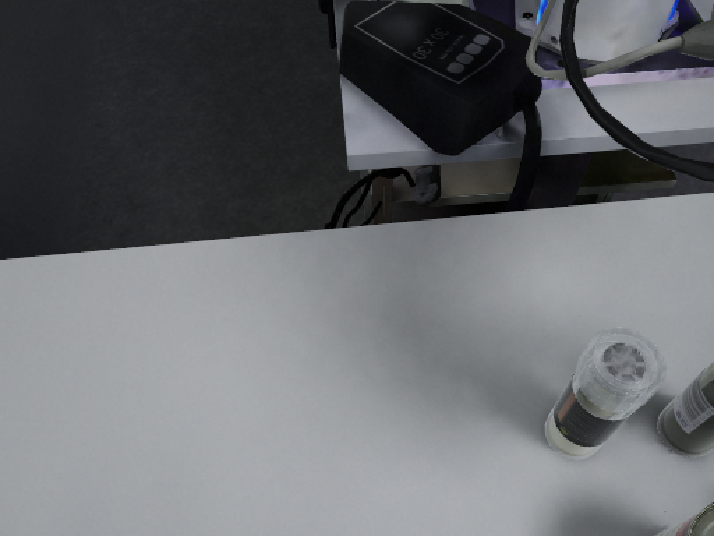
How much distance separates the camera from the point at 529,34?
693 millimetres

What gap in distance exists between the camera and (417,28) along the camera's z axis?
0.628 meters

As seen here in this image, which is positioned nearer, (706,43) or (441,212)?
(706,43)

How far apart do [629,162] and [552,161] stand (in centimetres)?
26.4

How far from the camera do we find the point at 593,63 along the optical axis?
667 mm

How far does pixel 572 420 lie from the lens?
0.416m

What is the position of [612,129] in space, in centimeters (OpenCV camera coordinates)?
(9.6, -5.2, 22.5)

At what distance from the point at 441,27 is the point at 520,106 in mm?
120

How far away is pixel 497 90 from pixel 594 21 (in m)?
0.165

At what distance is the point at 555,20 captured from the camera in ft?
2.181

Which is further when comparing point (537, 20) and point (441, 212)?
point (441, 212)

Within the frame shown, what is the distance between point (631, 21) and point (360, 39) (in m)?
0.287

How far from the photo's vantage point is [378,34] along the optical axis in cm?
62.5

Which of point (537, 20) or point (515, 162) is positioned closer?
point (537, 20)

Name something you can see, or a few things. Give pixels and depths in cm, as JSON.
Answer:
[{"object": "black box", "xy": [465, 55], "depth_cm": 60.2}, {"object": "clear shaker", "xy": [611, 394], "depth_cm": 35.8}]

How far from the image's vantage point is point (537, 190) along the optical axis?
867 mm

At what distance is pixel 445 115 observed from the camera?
584mm

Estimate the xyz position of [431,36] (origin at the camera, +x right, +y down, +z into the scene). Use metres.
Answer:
(0.077, -0.237, 0.619)
